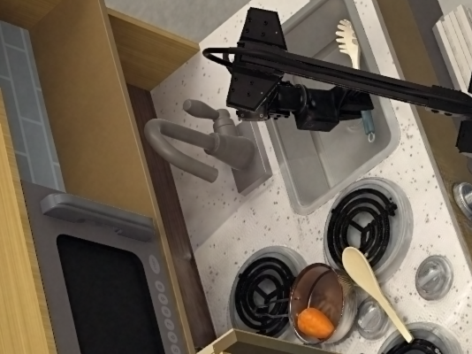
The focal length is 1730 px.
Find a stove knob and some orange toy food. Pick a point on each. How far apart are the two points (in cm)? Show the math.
Stove knob: pixel (432, 280), depth ~ 198.5 cm
Orange toy food: pixel (323, 324), depth ~ 205.0 cm
Difference in the image plane ~ 13.9 cm
Depth difference = 205.0 - 198.5 = 6.5 cm
Total distance = sqrt(difference in the image plane**2 + depth difference**2) = sqrt(13.9**2 + 6.5**2) = 15.3 cm
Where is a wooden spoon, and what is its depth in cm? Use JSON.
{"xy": [360, 275], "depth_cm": 204.5}
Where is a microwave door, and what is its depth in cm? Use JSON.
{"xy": [92, 286], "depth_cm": 183.8}
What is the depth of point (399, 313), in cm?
201.9
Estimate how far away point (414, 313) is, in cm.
200.4
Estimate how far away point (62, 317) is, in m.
1.764
